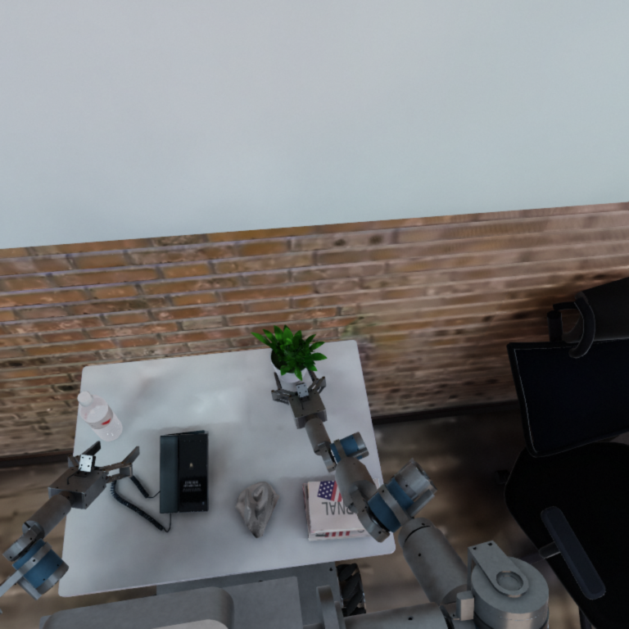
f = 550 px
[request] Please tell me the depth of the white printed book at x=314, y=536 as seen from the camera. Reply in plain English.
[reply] The range from the camera to the white printed book at x=314, y=536 is 1.33 m.
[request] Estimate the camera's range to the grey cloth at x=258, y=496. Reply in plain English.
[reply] In camera coordinates, the grey cloth at x=258, y=496 has a depth of 1.38 m.
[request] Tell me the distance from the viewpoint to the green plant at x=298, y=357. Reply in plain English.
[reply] The range from the camera to the green plant at x=298, y=357 is 1.45 m.
